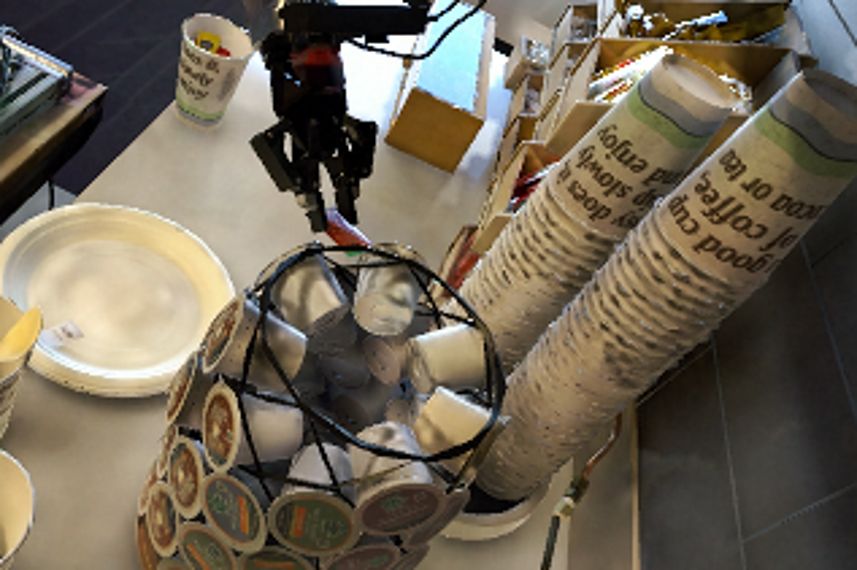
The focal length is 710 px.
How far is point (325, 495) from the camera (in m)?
0.364
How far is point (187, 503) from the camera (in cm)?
43.2
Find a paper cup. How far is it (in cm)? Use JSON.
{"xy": [198, 68], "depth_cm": 82.0}
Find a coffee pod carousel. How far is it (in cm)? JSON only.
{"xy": [366, 447], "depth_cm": 34.5}
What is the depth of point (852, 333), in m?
0.486
